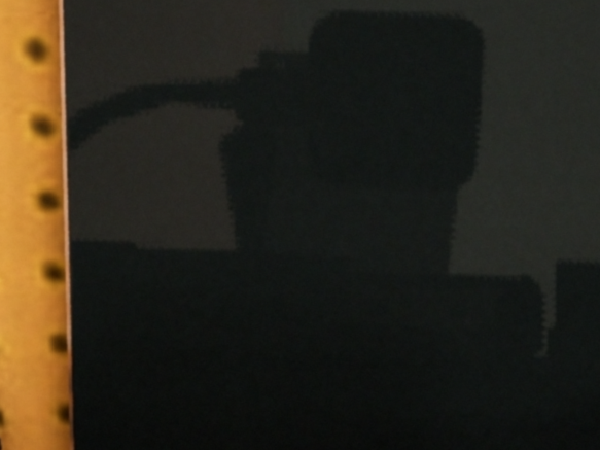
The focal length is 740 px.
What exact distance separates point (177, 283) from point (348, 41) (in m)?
0.04

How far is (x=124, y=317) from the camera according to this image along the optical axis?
97mm

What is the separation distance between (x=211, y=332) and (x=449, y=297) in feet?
0.10

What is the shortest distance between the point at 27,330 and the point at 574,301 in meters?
0.07

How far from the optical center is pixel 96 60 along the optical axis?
3.63 inches

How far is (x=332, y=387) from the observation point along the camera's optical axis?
96mm

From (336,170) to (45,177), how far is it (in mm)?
40

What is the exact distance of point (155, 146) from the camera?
9.3 centimetres

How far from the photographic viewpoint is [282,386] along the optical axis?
97 mm

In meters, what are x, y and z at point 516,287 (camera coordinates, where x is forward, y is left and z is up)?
(0.093, -0.027, -0.008)

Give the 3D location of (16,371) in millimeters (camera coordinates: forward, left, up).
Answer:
(109, 39, -20)

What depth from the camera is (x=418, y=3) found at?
88mm

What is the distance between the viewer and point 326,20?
8.9 centimetres

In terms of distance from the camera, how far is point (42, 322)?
0.11 metres

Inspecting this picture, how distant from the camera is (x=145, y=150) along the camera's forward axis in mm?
93

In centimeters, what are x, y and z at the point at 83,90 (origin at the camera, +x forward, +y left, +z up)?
(9.3, 2.6, 1.6)

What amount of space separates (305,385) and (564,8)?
57 mm
